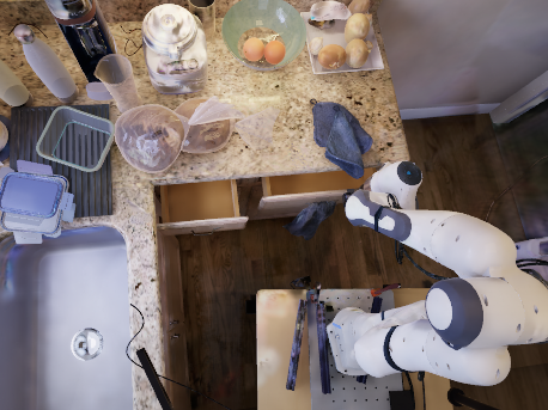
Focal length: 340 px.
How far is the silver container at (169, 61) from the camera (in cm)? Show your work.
Physical size ≈ 20.3 cm
Opposite edges: (143, 51), (206, 46)
Size in pixels = √((206 - 143)² + (51 - 46)²) = 63 px
Depth = focal length · physical size / size in pixels = 340 · 20.3 / 63 = 109.6 cm
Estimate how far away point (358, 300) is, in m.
1.238
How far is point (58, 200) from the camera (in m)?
1.047
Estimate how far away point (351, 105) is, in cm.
123.8
